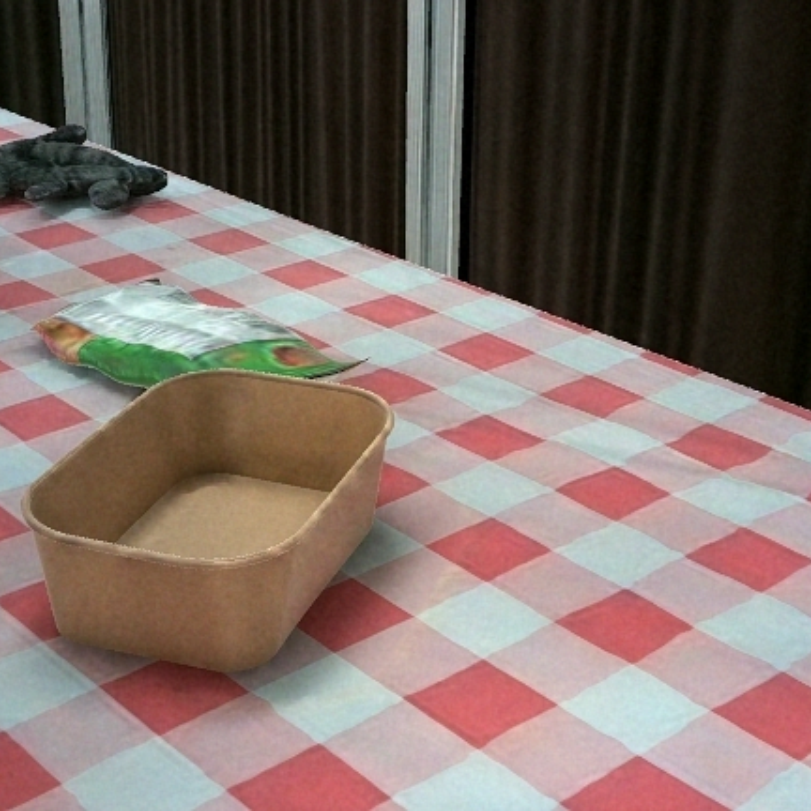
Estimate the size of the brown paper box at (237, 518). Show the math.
Real size ≈ 13.7 cm
Opposite edges: (37, 478), (360, 544)
Size in the image = sqrt((360 - 37)^2 + (544 - 478)^2) = 330 px
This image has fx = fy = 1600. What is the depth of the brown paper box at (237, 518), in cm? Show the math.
Depth = focal length * real size / size in the image = 1600 * 13.7 / 330 = 66.4 cm
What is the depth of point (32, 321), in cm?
92.3
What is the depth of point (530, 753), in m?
0.572
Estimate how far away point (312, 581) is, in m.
0.645
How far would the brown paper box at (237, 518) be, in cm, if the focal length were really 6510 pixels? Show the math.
Depth = focal length * real size / size in the image = 6510 * 13.7 / 330 = 270.3 cm
